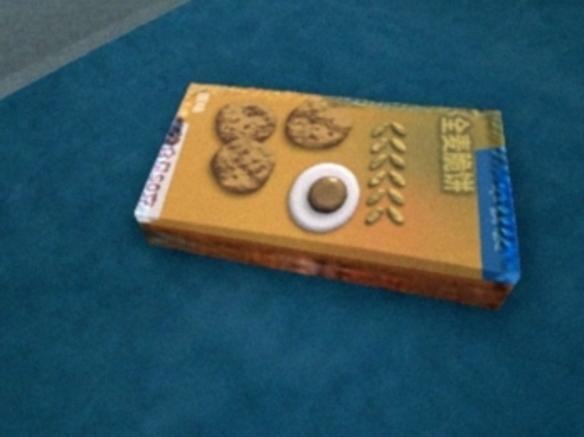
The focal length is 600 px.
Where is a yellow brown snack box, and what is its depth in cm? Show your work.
Position in the image: (285, 163)
Opposite edges: (161, 148), (514, 213)
Size in pixels = √((514 - 161)² + (213 - 148)²) = 359 px
Actual size ≈ 14.9 cm
Depth = focal length · actual size / size in pixels = 600 · 14.9 / 359 = 24.9 cm
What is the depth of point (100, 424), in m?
0.21
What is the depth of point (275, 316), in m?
0.23
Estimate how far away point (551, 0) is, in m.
0.35
